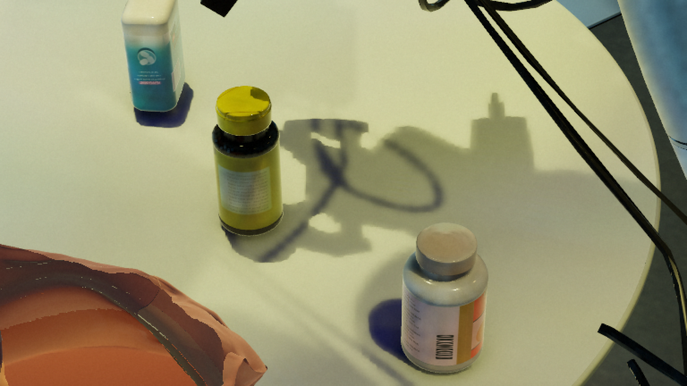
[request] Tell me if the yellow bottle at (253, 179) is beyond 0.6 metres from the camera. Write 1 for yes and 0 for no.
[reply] 1
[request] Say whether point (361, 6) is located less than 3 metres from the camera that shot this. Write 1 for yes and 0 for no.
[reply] 1
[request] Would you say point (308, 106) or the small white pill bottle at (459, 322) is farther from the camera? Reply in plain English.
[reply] Point (308, 106) is deeper.
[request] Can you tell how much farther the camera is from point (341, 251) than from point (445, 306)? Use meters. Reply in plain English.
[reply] Approximately 0.141 metres.
